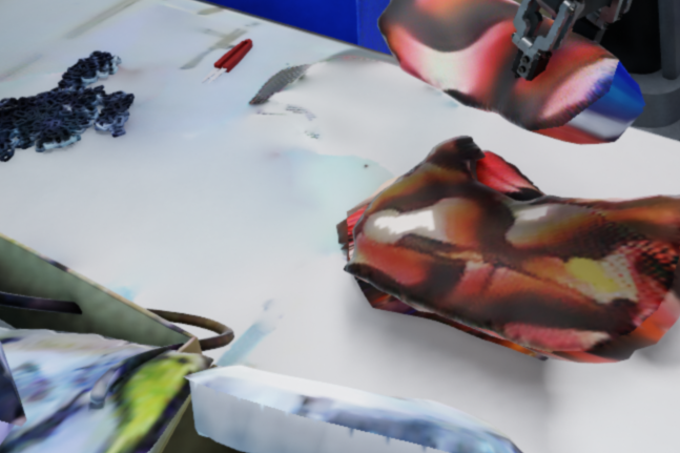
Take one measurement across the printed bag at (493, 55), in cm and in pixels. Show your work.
True size ≈ 22.8 cm
Endpoints: (388, 5), (632, 121)
Size in the image = √((632 − 388)² + (121 − 5)²) = 270 px
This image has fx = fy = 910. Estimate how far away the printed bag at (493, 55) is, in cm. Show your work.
Distance = focal length × true size ÷ size in the image = 910 × 22.8 ÷ 270 = 76.8 cm
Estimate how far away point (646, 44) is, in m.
1.381
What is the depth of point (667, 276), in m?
0.716
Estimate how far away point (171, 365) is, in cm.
50.7
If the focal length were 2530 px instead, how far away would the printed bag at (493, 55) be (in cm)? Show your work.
Distance = focal length × true size ÷ size in the image = 2530 × 22.8 ÷ 270 = 213.6 cm
